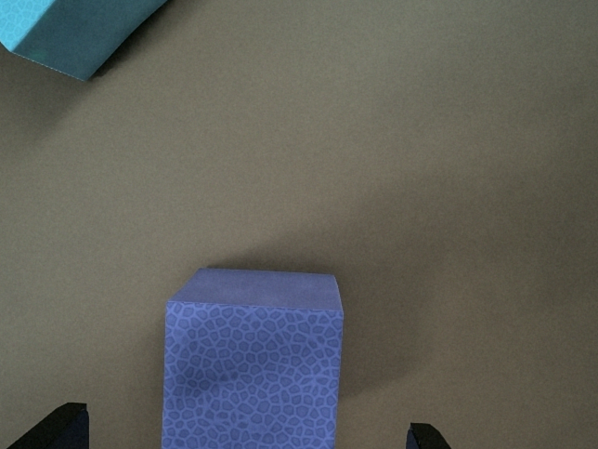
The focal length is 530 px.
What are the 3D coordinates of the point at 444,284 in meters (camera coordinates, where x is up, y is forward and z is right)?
(-0.027, 0.237, 0.064)

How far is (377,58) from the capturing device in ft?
0.745

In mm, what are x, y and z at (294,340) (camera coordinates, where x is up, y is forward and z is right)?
(-39, 177, -1)

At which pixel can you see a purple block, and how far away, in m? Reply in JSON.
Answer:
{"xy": [264, 391], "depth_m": 0.179}

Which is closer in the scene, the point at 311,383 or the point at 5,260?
the point at 311,383

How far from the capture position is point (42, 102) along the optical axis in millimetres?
229

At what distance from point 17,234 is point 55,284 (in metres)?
0.028

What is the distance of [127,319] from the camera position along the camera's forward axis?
0.783ft

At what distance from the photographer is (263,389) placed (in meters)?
0.179

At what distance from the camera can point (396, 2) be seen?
0.225 meters

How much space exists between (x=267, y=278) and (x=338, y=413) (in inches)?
2.94

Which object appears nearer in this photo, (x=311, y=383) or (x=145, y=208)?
(x=311, y=383)

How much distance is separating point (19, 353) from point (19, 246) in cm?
5.0

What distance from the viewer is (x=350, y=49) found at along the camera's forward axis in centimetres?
22.7

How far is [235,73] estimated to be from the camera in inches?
8.97

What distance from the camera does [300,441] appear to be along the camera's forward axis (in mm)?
180

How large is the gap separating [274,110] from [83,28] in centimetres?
8.0
